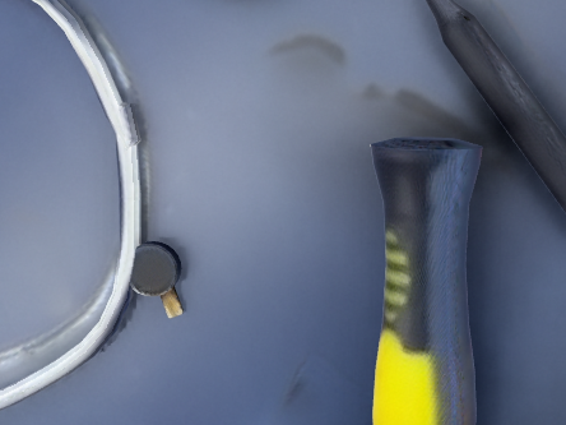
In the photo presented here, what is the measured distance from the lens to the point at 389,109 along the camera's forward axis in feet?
0.468

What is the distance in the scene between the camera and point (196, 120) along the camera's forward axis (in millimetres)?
149

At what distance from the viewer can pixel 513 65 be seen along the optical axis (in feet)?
0.452

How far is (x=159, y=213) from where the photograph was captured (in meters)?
0.153

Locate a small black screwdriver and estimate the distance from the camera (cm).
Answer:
[529, 115], 13.1 cm

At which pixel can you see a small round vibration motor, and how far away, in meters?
(162, 267), 0.150 meters

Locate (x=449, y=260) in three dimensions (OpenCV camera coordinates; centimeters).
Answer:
(2.5, 0.7, 11.6)

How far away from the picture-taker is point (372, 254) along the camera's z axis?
0.147 metres

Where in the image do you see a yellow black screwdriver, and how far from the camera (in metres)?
(430, 199), 0.113 metres

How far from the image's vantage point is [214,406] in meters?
0.157

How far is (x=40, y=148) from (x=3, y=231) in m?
0.018

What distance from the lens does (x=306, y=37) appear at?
143mm

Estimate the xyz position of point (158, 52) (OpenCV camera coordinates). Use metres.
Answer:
(-0.021, -0.028, 0.148)

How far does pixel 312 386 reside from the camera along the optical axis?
15.4cm
